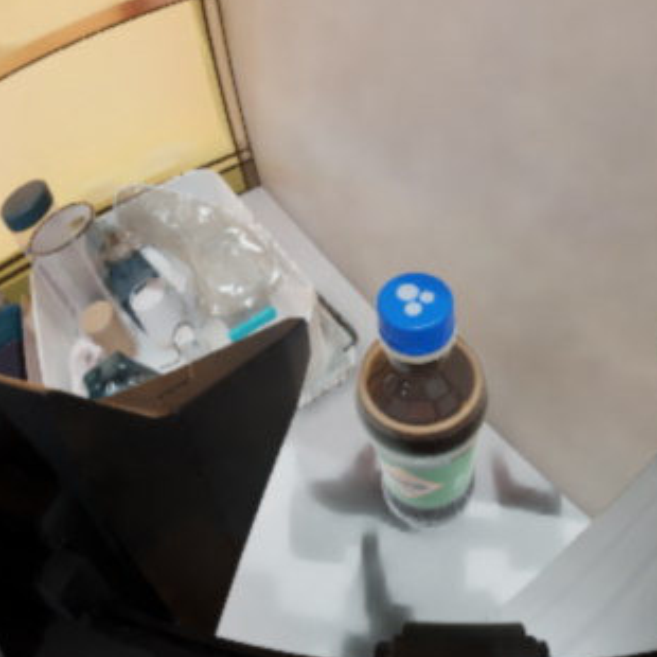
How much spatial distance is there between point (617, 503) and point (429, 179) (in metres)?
1.146

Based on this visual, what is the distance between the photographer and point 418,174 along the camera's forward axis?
27.9cm

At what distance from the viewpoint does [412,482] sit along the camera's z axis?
0.257 metres

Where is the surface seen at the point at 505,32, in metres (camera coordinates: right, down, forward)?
(0.066, -0.119, 0.158)

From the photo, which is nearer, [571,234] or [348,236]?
[571,234]

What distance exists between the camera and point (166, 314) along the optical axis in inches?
18.38

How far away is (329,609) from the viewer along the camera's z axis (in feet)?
1.063

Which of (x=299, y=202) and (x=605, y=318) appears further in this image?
(x=299, y=202)

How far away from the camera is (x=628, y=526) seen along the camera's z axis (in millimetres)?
983

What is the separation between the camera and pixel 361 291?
0.497 metres

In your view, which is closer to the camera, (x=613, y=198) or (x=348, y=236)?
(x=613, y=198)

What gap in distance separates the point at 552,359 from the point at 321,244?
0.336 metres

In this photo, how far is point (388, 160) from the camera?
302mm

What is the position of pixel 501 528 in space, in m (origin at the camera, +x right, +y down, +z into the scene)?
(0.123, 0.158, 0.334)

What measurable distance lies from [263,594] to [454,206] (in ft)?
1.030

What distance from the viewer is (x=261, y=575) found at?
1.144ft

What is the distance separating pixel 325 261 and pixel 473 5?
0.392 m
